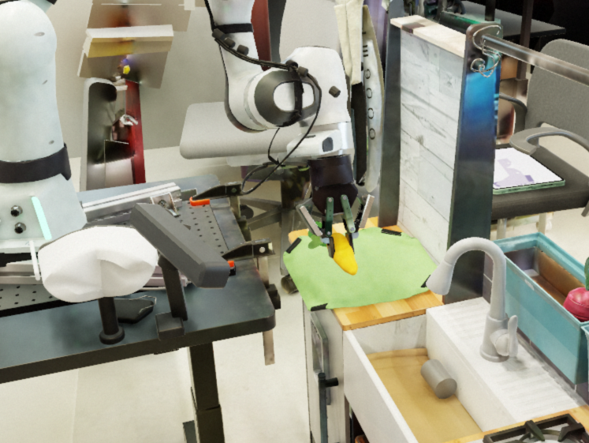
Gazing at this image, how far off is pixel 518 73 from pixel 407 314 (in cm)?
147.3

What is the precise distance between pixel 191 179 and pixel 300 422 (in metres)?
0.742

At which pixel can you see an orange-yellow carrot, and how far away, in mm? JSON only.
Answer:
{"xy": [346, 250], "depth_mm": 1270}

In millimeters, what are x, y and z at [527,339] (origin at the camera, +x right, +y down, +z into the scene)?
(395, 200, 1256)

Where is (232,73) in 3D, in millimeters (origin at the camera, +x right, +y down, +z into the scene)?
(-106, -252, 1267)

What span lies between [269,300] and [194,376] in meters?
0.353

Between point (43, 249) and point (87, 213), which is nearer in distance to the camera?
point (43, 249)

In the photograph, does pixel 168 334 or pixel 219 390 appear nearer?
pixel 168 334

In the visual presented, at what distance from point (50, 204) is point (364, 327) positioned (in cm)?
58.0

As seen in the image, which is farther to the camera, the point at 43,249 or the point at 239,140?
the point at 239,140

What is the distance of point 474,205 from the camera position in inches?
51.35

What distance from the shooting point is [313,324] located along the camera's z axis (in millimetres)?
1555

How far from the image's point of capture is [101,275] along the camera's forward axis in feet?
3.396

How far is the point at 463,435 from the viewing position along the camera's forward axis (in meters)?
1.204

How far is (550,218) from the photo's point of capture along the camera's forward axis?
2.829 metres

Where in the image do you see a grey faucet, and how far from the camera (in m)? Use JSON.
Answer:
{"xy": [438, 279], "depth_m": 1.172}

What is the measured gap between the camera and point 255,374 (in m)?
2.159

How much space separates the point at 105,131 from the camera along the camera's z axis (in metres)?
2.656

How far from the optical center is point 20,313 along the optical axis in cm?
117.0
